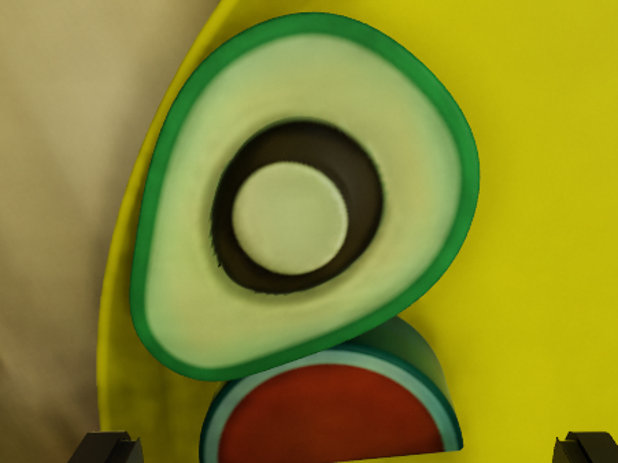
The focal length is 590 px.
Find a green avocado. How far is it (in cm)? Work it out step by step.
Position in the image: (335, 165)
Edges: (131, 267), (458, 104)
Apparent size = √((458 − 131)² + (267 − 104)²) = 365 px
Real size ≈ 5.8 cm
Distance = focal length × real size ÷ apparent size = 590 × 5.8 ÷ 365 = 9.4 cm
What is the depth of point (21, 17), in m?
0.111
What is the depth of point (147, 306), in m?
0.100
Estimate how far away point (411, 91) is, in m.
0.085
